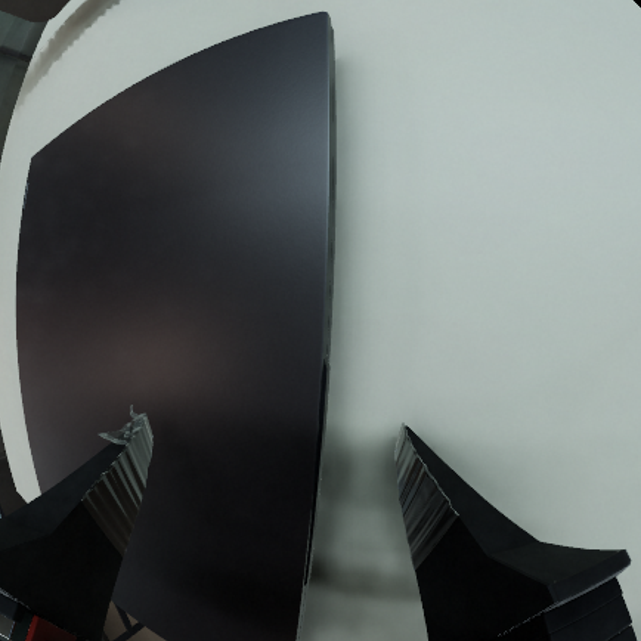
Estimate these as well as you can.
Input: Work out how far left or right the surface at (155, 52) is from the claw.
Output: 8.6 centimetres left
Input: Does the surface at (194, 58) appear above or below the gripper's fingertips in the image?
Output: above
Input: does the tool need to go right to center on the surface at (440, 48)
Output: yes
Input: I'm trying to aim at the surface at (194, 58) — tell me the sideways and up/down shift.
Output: 3.8 centimetres left / 13.8 centimetres up
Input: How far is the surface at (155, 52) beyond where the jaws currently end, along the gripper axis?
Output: around 15.2 centimetres
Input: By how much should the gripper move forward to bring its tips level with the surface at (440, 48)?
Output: around 5.7 centimetres
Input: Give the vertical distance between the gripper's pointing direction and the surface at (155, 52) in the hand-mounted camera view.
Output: 17.4 centimetres up
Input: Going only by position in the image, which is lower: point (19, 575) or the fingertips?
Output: point (19, 575)
